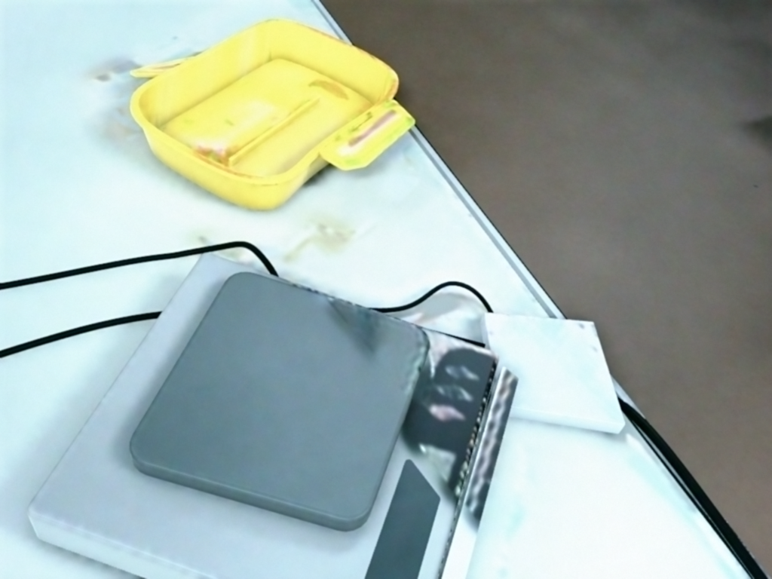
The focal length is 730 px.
Operator: Tell me how wide the weighing pan is. I need it in metres.
Robot: 0.113
Operator: How much distance separates the camera from the yellow box near (223,59) in metres?
Robot: 0.580
Operator: The weighing pan is how far from the camera in metres?
Robot: 0.353
